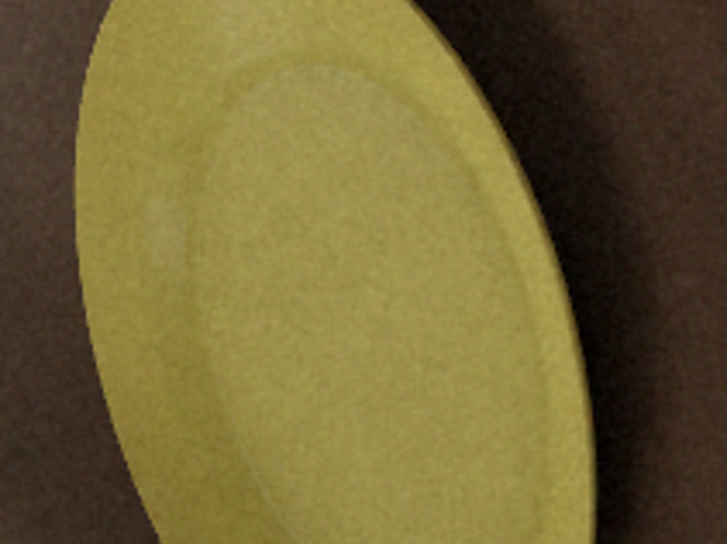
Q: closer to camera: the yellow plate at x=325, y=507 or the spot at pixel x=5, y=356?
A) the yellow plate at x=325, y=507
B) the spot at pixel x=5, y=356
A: A) the yellow plate at x=325, y=507
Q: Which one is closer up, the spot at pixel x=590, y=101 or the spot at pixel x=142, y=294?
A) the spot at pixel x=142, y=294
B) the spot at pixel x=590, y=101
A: B) the spot at pixel x=590, y=101
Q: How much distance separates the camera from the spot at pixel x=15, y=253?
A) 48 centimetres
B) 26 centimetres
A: A) 48 centimetres
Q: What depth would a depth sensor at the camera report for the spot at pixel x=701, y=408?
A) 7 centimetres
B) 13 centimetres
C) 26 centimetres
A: C) 26 centimetres
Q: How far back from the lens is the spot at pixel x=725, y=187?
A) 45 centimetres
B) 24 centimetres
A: B) 24 centimetres
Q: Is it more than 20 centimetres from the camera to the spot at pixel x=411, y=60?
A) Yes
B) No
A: A) Yes
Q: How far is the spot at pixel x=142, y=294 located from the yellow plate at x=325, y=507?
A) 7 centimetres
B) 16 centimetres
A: A) 7 centimetres
